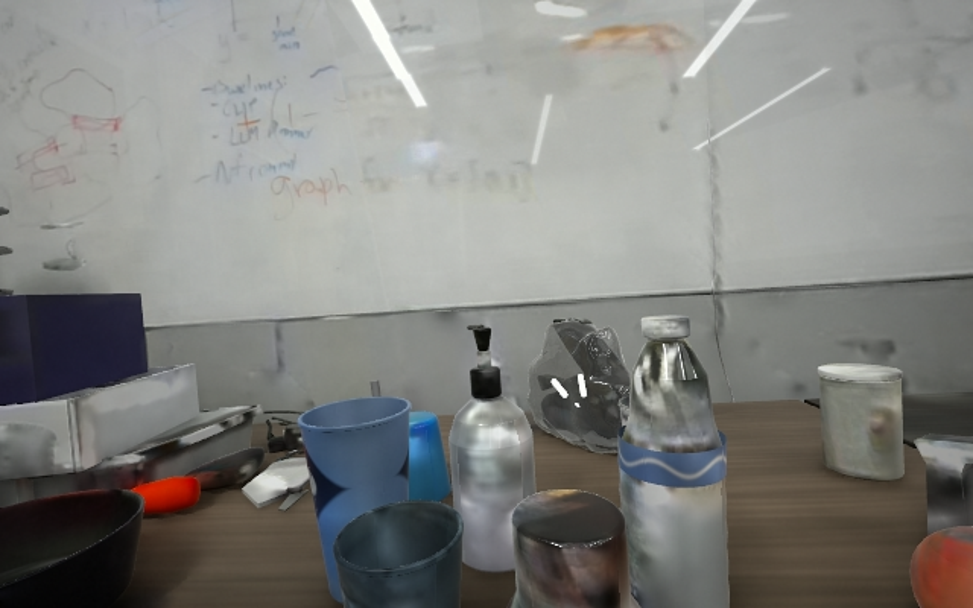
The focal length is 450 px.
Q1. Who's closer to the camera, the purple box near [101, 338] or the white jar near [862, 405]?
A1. Comparing how far the purple box near [101, 338] and the white jar near [862, 405] are from the camera, the nearer is the white jar.

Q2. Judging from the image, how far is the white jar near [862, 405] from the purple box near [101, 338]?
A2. The distance from the white jar near [862, 405] to the purple box near [101, 338] is 84.8cm.

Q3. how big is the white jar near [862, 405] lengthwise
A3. The physical length of the white jar near [862, 405] comes to roughly 12.2cm.

